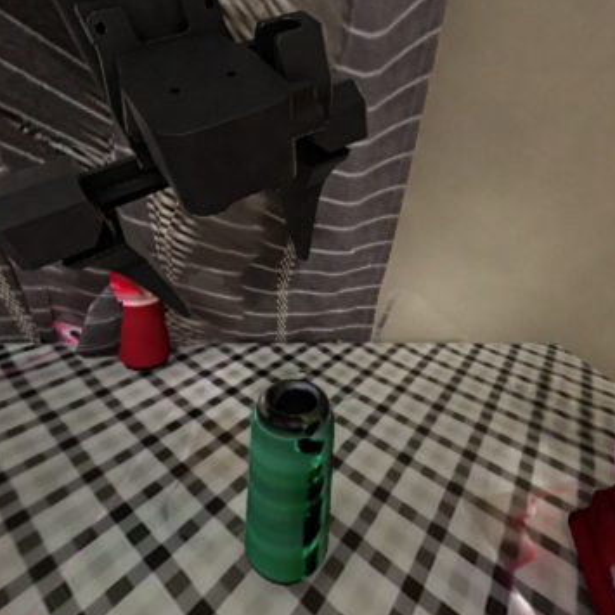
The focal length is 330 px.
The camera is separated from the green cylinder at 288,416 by 5.4 inches.
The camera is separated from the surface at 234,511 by 8.3 inches.
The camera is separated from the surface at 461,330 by 18.0 inches.
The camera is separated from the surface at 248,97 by 4.4 inches.
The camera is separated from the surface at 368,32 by 12.1 inches.
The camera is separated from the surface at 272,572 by 6.5 inches.
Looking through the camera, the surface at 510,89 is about 13.5 inches away.
